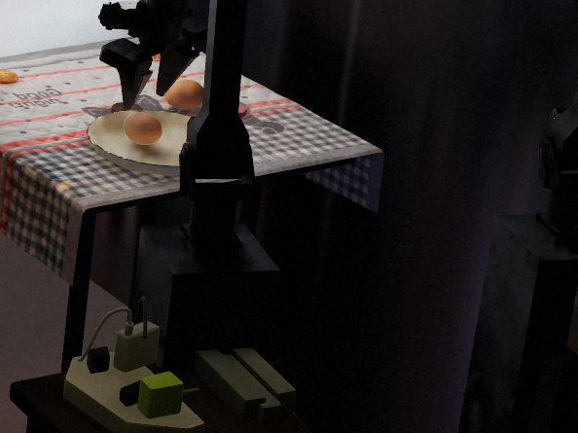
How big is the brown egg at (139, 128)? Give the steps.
Physical size ≈ 5.4 cm
Endpoints: (123, 128), (162, 128)
Size in the image = 162 - 123 = 39 px
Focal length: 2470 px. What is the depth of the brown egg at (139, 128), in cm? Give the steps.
Depth = focal length * physical size / size in the image = 2470 * 5.4 / 39 = 342.0 cm
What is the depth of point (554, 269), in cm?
321.6
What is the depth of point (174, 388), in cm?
292.1
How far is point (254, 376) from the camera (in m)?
3.063
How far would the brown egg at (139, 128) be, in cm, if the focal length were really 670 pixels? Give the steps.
Depth = focal length * physical size / size in the image = 670 * 5.4 / 39 = 92.8 cm
